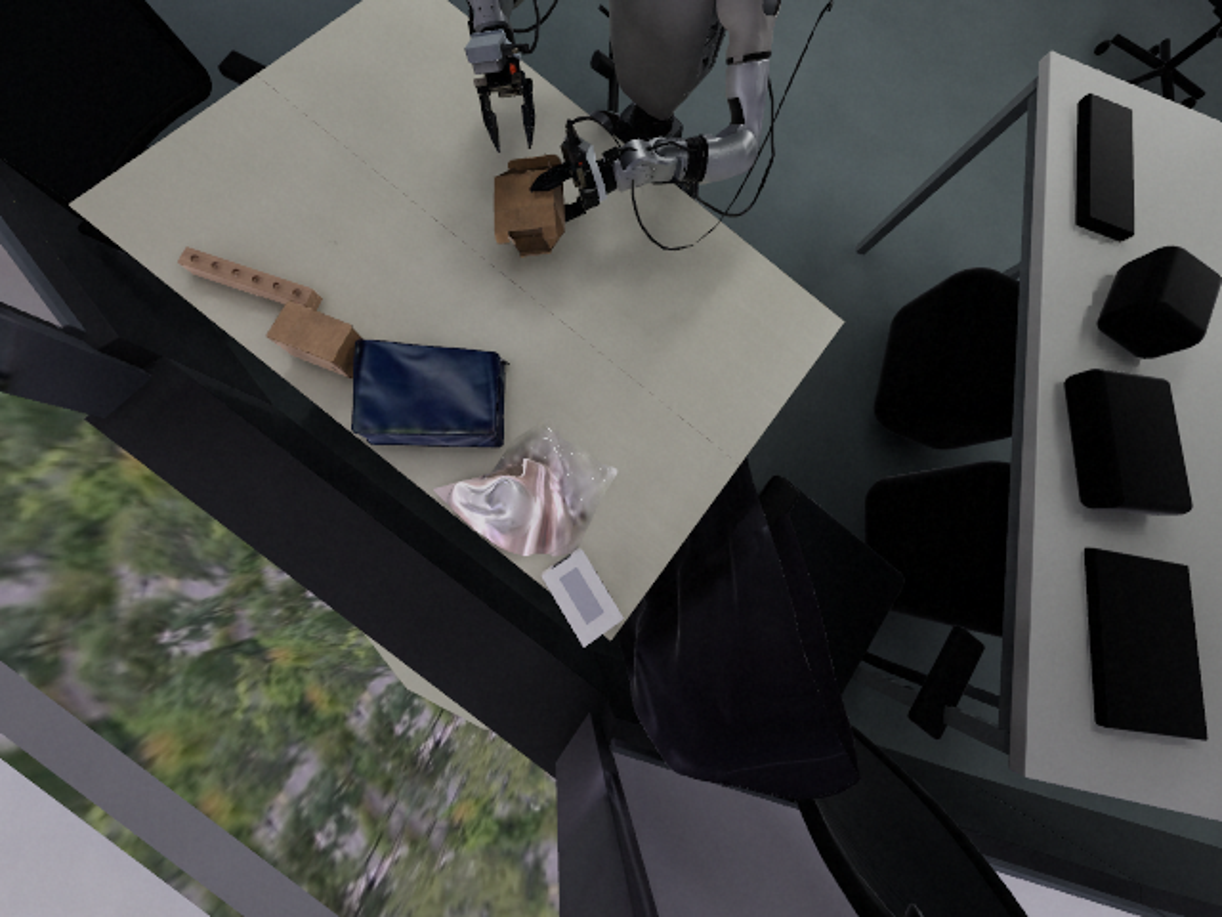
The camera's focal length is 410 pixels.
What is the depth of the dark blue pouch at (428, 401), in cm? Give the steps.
Physical span ≈ 16.4 cm
Edges: (425, 446), (432, 346)
Span in pixels = √((432 − 425)² + (446 − 346)²) = 100 px
Depth = focal length × physical span / span in pixels = 410 × 16.4 / 100 = 67.2 cm
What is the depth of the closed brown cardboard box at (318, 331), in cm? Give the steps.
Physical span ≈ 7.6 cm
Edges: (307, 360), (325, 315)
Span in pixels = √((325 − 307)² + (360 − 315)²) = 48 px
Depth = focal length × physical span / span in pixels = 410 × 7.6 / 48 = 64.9 cm
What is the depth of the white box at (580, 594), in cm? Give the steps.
Physical span ≈ 12.7 cm
Edges: (560, 559), (603, 632)
Span in pixels = √((603 − 560)² + (632 − 559)²) = 85 px
Depth = focal length × physical span / span in pixels = 410 × 12.7 / 85 = 61.3 cm
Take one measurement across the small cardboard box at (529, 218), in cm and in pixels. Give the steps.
Physical span ≈ 17.8 cm
Edges: (529, 156), (529, 255)
Span in pixels = 255 − 156 = 99 px
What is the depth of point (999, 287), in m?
1.392
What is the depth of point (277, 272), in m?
0.704
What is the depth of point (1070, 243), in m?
1.011
